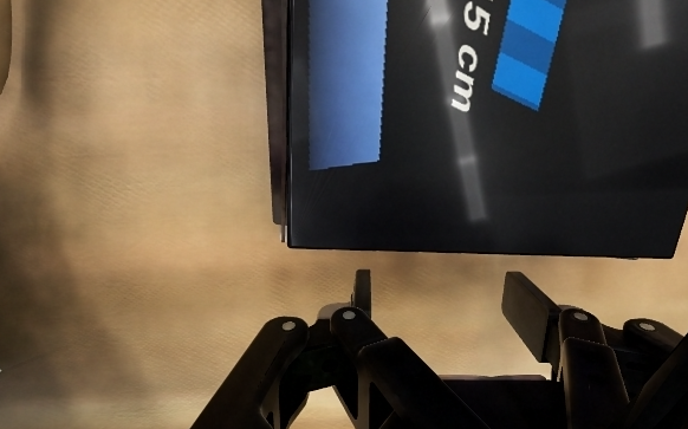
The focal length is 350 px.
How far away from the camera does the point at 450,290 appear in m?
0.179

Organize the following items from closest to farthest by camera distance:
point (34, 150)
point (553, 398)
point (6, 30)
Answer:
point (553, 398) → point (6, 30) → point (34, 150)

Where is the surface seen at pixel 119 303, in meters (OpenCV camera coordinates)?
(-0.112, 0.045, 0.193)

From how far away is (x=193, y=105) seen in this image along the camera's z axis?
0.509 ft

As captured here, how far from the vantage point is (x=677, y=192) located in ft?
0.337

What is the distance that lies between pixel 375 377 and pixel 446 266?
100 millimetres

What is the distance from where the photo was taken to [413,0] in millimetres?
91

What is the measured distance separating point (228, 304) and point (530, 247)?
14.8 cm

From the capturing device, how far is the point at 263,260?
0.180 meters

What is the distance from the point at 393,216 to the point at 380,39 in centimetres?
5.1

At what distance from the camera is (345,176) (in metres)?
0.106

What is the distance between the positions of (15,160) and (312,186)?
14.7cm

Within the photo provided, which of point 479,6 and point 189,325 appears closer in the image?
point 479,6

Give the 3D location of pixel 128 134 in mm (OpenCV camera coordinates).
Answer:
(-91, -35, 161)

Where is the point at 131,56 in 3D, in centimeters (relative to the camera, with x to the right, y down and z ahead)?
(-8.4, -6.4, 15.0)

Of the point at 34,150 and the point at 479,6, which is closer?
the point at 479,6

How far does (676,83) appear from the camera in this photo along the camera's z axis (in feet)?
0.306

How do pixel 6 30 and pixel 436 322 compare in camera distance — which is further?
pixel 436 322

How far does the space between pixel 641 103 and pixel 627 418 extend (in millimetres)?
88

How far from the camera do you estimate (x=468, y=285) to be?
0.177 m

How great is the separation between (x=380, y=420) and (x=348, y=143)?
0.077 m

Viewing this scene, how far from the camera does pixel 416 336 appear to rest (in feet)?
0.625

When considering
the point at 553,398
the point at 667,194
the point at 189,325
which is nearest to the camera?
the point at 553,398
